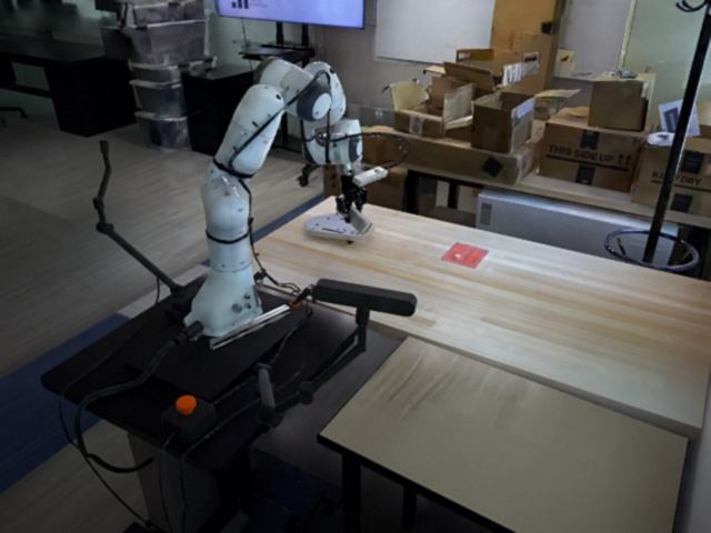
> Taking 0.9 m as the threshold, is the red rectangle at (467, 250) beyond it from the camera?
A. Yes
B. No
A
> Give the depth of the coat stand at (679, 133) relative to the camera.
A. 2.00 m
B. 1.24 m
A
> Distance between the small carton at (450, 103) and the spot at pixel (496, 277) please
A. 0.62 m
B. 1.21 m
B
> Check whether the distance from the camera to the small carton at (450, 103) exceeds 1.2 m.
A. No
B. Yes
B
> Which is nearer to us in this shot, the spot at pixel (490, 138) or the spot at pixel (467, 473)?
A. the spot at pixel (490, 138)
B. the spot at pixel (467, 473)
B
